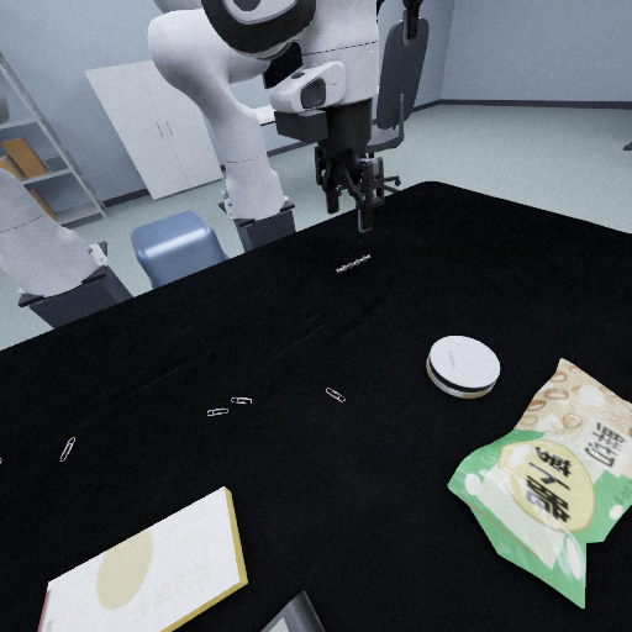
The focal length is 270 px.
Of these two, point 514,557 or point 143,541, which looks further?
point 143,541

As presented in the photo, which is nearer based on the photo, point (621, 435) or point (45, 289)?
point (621, 435)

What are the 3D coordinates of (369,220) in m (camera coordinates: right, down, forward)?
(0.081, -0.143, 0.402)

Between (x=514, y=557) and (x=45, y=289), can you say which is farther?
(x=45, y=289)

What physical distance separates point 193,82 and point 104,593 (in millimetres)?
741

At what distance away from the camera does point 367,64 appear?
0.292m

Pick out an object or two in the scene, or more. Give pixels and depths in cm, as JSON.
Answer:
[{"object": "round tin", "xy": [441, 385], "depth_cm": 31.4}]

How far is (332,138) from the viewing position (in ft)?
1.120

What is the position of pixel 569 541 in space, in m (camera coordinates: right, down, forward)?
(0.185, 0.164, 0.196)

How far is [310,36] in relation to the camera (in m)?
0.278

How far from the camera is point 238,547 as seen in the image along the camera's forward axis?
23.3 centimetres

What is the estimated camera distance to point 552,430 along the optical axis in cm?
25.2

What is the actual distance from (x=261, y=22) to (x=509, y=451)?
17.85 inches

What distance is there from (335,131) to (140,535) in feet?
1.551

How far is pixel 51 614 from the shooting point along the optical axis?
21.1 cm

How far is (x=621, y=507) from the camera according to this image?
8.03 inches

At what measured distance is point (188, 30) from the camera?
0.474m

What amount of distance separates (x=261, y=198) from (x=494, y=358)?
637 mm
